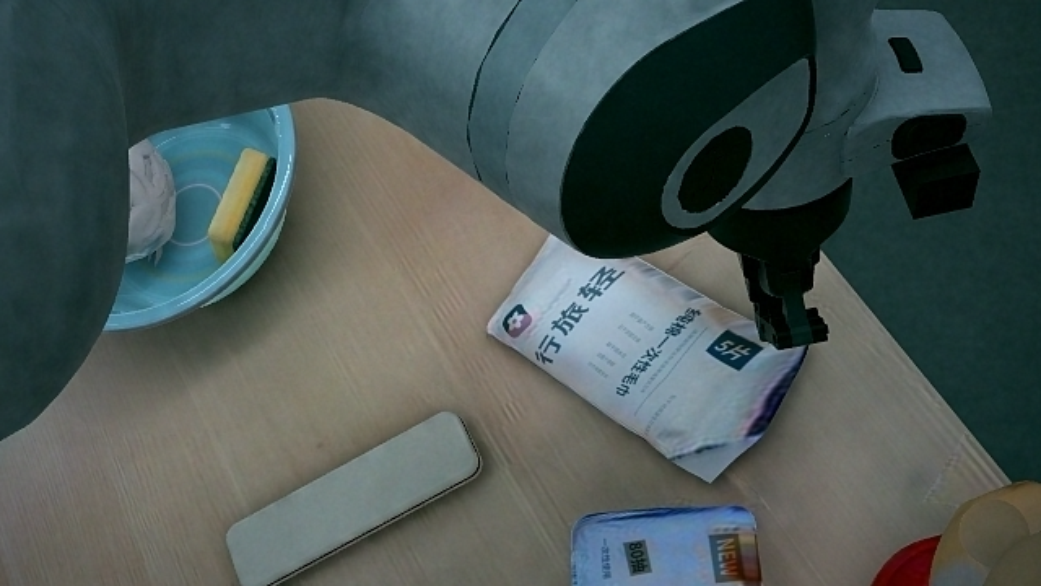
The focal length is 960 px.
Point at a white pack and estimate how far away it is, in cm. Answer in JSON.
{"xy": [614, 358], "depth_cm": 60.5}
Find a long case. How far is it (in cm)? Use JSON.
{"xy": [298, 528], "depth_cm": 60.9}
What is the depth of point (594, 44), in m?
0.29
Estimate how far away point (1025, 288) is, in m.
1.30
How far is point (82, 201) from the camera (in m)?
0.18
